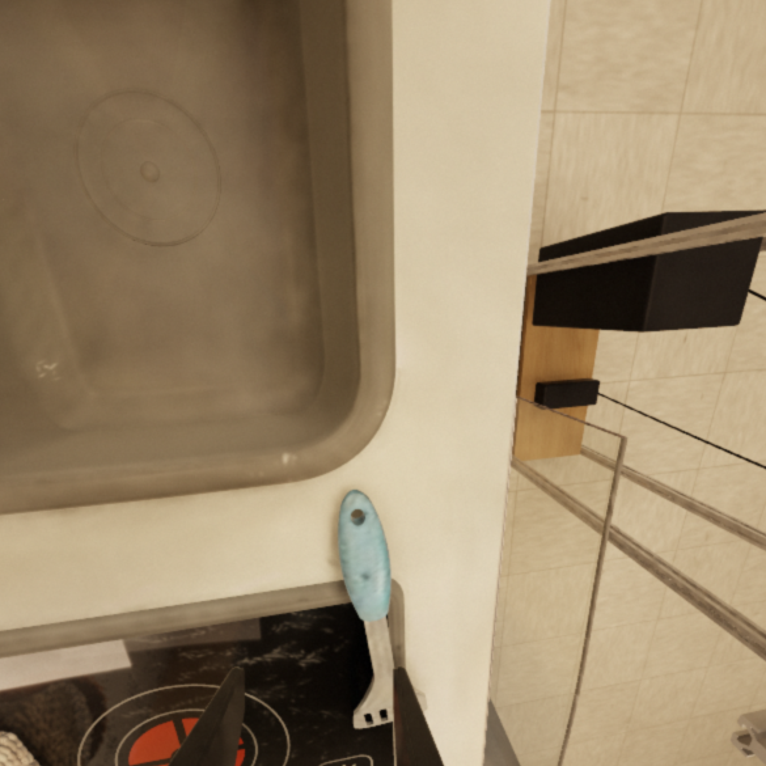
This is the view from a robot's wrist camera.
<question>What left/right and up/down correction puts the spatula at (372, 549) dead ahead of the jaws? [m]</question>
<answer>Centering the claw on the spatula means moving it 0.016 metres right and 0.016 metres up.</answer>
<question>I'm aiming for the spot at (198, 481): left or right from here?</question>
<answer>The spot at (198, 481) is positioned to the gripper's left.</answer>
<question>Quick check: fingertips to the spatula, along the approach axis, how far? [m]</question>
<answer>The approach-axis offset between the TCP and the spatula is 0.042 metres.</answer>
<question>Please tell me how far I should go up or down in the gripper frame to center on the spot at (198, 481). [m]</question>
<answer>The up/down offset of the spot at (198, 481) from the tool axis, in the gripper's frame, is 0.045 metres up.</answer>
